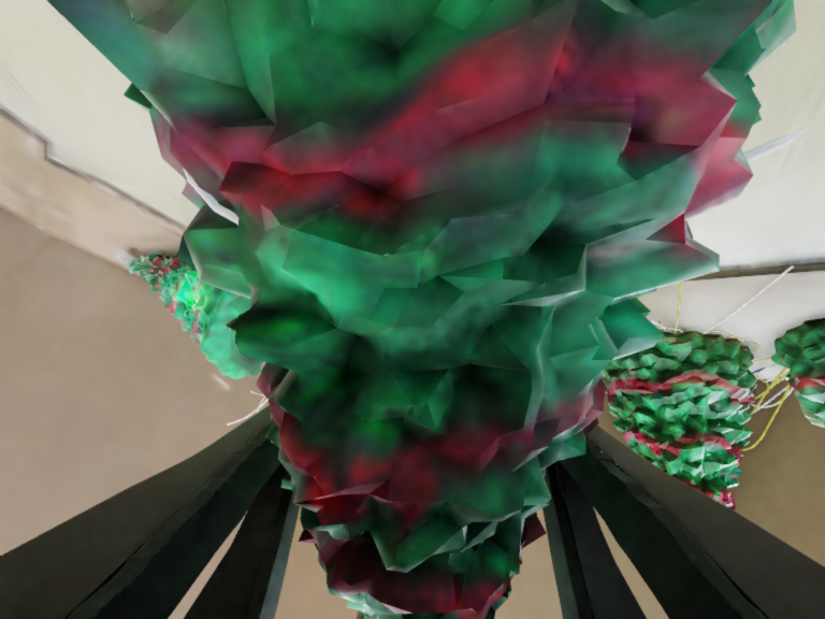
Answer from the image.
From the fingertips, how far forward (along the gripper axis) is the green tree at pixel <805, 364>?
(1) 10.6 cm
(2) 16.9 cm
1

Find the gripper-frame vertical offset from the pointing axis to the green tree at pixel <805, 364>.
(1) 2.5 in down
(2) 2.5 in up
1

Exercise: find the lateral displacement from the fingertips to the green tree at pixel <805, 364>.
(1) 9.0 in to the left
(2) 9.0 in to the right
2

